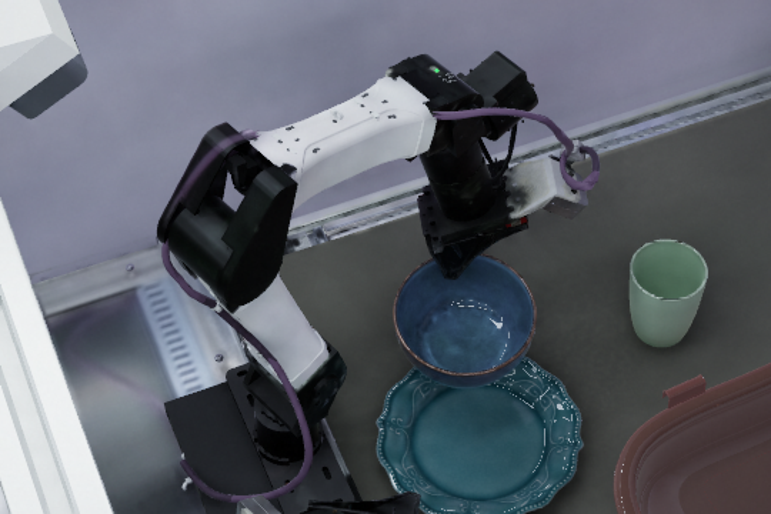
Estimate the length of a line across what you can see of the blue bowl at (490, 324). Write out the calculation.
Actual size ~ 14.0 cm
Edges: (395, 329), (536, 314)
Size in the image = sqrt((536 - 395)**2 + (329 - 314)**2) = 142 px
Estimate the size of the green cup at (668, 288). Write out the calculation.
Actual size ~ 11.6 cm
Edges: (668, 239), (668, 346)
Size in the image = 346 - 239 = 107 px
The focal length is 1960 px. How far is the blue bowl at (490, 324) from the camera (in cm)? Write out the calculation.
Depth = focal length * actual size / size in the image = 1960 * 14.0 / 142 = 193.2 cm
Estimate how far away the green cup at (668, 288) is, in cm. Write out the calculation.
Depth = focal length * actual size / size in the image = 1960 * 11.6 / 107 = 212.5 cm
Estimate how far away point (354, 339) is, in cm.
206.9
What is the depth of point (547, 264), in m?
2.130
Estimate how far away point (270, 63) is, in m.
2.010
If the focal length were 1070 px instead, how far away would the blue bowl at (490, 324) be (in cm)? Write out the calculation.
Depth = focal length * actual size / size in the image = 1070 * 14.0 / 142 = 105.5 cm
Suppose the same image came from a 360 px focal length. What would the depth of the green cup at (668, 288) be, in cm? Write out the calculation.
Depth = focal length * actual size / size in the image = 360 * 11.6 / 107 = 39.0 cm
